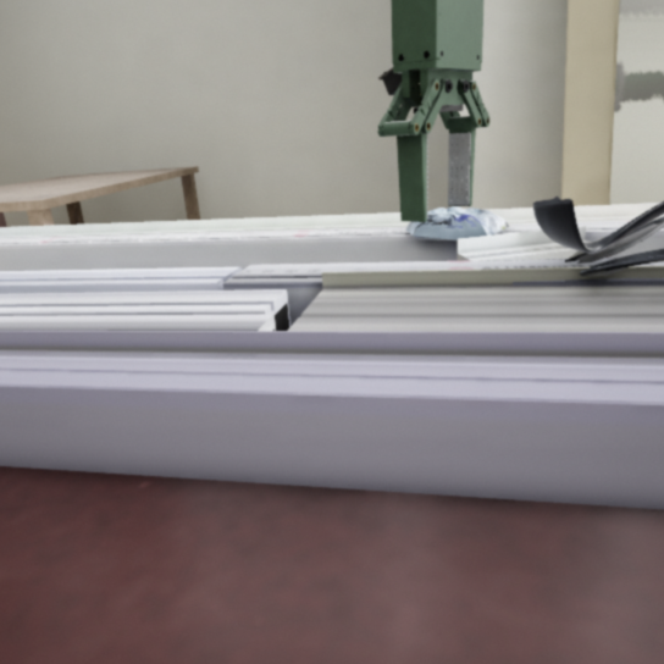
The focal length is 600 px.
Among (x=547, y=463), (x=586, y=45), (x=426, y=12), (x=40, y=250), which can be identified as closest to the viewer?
(x=547, y=463)

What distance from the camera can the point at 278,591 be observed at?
0.216m

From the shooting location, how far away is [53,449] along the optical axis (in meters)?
0.304

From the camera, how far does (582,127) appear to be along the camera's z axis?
5.866ft

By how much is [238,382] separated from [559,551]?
0.152 meters

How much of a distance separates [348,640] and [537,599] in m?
0.067

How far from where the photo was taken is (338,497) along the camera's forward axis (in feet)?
0.883

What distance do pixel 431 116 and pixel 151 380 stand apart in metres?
0.334

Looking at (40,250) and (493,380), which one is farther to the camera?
(40,250)

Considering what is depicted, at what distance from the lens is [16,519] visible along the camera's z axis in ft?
0.881

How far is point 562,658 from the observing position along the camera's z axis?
18.2 cm

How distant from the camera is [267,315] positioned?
362 millimetres

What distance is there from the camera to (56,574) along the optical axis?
232 mm

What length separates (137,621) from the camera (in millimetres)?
206

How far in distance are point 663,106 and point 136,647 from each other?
77.99 inches

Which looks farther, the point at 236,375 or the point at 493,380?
the point at 236,375

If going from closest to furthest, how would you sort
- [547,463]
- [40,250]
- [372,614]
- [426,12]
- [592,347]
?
[372,614] < [547,463] < [592,347] < [426,12] < [40,250]

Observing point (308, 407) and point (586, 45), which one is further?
point (586, 45)

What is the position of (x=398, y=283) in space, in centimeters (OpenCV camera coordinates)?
(4.6, -3.3, 41.6)

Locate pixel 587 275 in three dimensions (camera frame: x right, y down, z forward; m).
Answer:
(0.158, -0.035, 0.378)

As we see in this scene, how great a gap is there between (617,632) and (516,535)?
5.3 cm

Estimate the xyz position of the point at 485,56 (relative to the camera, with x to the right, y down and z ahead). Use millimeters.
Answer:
(482, -867, 1941)

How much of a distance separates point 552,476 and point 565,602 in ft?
0.195
